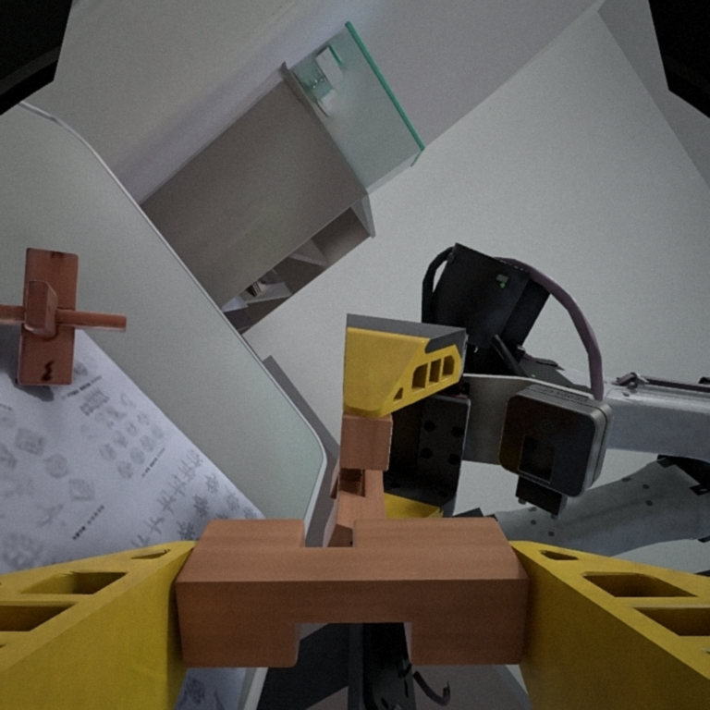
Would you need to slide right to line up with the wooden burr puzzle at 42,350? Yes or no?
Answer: no
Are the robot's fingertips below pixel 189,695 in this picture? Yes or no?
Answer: No.
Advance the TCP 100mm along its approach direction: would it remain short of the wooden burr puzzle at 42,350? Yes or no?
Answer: yes
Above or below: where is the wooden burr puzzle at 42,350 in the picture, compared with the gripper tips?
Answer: The wooden burr puzzle at 42,350 appears above the gripper tips in the picture.
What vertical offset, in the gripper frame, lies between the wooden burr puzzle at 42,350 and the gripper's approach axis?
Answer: The gripper's vertical error to the wooden burr puzzle at 42,350, expressed in its own frame, is 12mm up.
